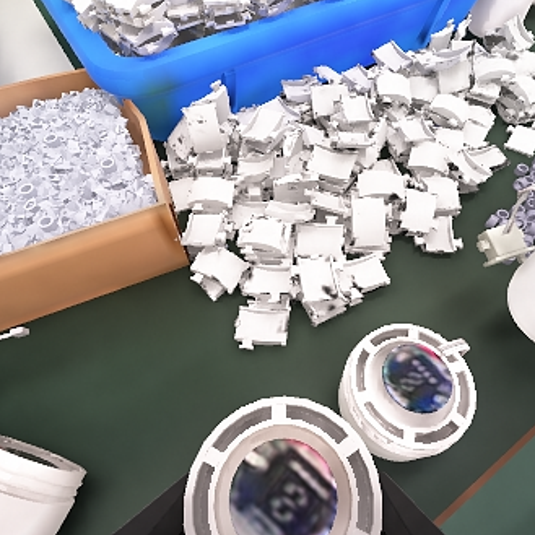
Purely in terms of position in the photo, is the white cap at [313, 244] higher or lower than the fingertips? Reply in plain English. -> In the photo, the white cap at [313, 244] appears higher than the fingertips.
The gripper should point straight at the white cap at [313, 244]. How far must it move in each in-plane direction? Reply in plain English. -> The sideways and vertical offset from the gripper's axis to the white cap at [313, 244] is 1.0 cm to the right and 5.1 cm up.
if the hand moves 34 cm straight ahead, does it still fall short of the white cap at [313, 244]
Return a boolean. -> False
